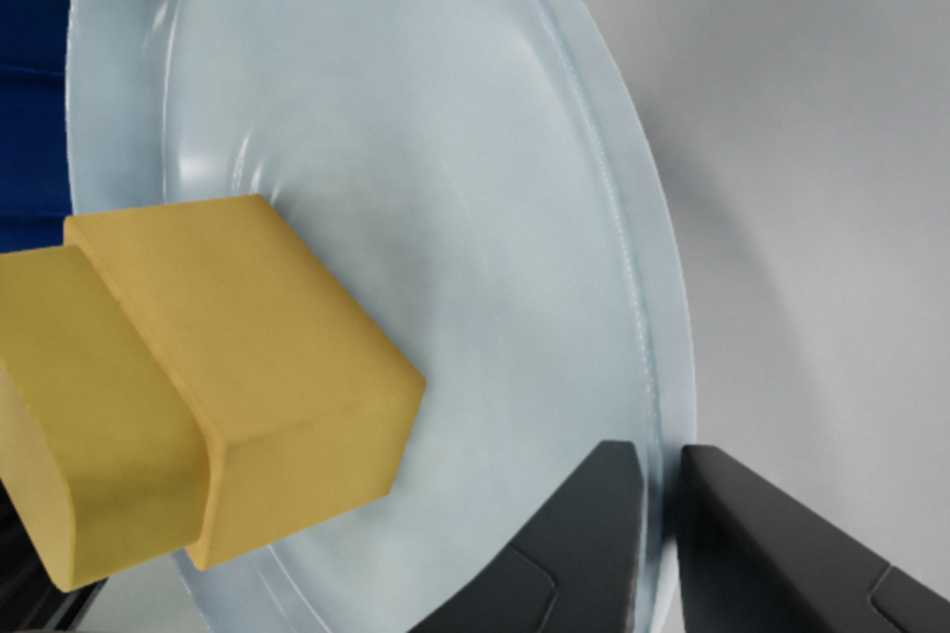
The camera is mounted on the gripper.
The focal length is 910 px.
Input: Hey, is the yellow block located at (182, 419) within 30 millimetres of your fingertips right now? (Y/N)
Output: N
